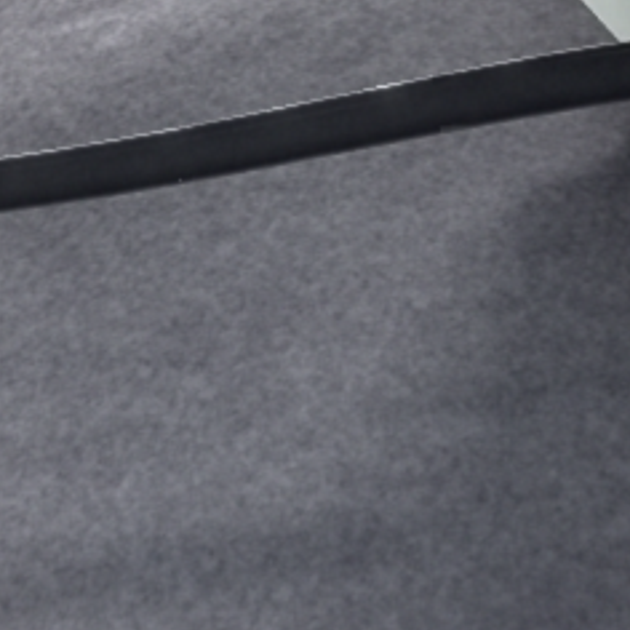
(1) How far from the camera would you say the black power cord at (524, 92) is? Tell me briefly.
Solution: Around 132mm.
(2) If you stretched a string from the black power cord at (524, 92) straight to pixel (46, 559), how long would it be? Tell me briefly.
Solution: roughly 100mm
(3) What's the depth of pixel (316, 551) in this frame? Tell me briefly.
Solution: Depth: 153mm.
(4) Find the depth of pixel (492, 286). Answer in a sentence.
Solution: That's 175mm.
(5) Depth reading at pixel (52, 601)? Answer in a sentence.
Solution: The depth is 158mm.
